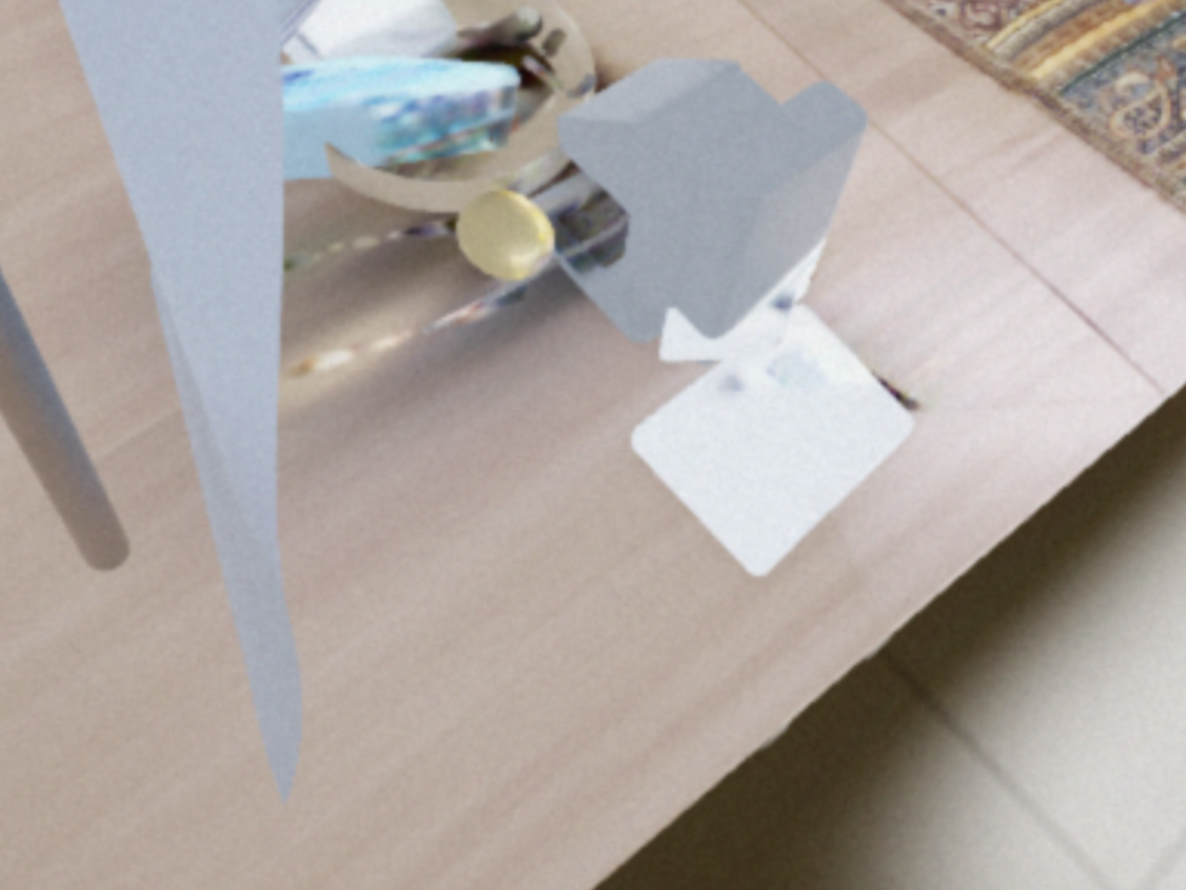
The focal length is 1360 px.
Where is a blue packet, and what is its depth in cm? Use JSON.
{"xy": [315, 97], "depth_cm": 76.6}
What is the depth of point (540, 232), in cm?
78.0
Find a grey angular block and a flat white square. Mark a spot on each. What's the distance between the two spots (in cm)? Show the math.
Grey angular block: at (771, 189), depth: about 65.0 cm
Flat white square: at (796, 432), depth: about 75.7 cm
Offset in the image plane: about 12.8 cm
Depth offset = 75.7 - 65.0 = 10.7 cm
Total distance = sqrt(offset in the image plane^2 + depth offset^2) = sqrt(12.8^2 + 10.7^2) = 16.7 cm
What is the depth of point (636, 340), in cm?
78.7
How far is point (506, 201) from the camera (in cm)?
78.4
